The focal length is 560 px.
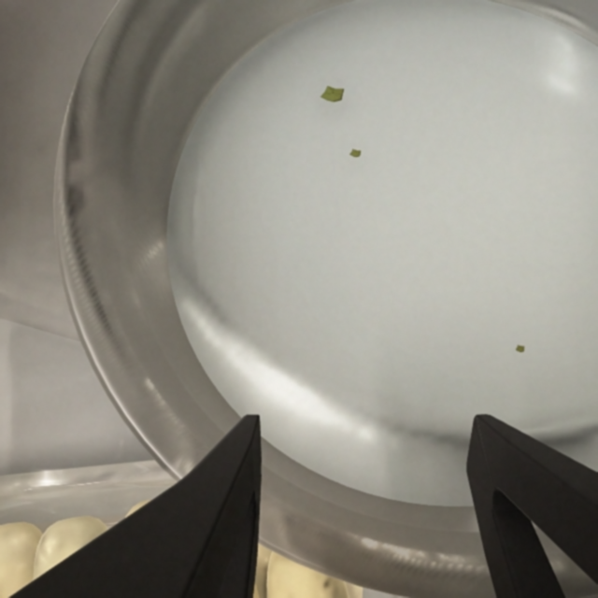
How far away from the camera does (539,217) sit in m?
0.22

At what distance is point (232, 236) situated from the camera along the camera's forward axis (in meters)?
0.21

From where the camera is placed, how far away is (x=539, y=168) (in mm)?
223

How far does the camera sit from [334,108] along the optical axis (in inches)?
9.24

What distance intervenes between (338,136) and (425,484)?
0.14 meters

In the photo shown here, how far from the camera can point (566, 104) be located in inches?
9.21

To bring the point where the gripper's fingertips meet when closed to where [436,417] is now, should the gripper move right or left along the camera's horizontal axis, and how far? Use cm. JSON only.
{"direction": "right", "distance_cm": 3.4}

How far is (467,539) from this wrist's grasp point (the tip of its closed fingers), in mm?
64

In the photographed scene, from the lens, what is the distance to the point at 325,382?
0.637ft

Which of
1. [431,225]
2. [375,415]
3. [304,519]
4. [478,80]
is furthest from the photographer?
[478,80]

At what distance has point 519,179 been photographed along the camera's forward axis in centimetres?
22.1

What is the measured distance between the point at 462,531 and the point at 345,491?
0.04m

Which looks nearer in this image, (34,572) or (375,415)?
(375,415)

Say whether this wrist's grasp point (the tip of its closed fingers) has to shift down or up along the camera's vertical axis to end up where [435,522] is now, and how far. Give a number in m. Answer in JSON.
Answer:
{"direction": "down", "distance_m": 0.037}

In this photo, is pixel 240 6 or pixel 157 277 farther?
pixel 240 6

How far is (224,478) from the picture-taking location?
0.08 meters

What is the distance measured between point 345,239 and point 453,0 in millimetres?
128

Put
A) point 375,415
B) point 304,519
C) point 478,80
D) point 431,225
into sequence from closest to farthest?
point 304,519
point 375,415
point 431,225
point 478,80

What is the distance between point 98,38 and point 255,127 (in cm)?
6.9

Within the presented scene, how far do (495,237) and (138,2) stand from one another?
152 millimetres

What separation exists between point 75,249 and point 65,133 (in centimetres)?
3.9

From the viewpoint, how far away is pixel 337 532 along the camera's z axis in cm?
14.0

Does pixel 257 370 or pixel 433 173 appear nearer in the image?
pixel 257 370

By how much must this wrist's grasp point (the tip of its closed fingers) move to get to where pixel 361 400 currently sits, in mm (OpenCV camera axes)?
(8, 6, 80)

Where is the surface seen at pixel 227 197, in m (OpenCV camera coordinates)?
(-0.028, -0.040, 0.220)

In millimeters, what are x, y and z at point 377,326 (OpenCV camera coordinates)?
(28, 10, 200)

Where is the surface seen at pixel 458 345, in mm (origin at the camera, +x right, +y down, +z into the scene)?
(56, 16, 198)
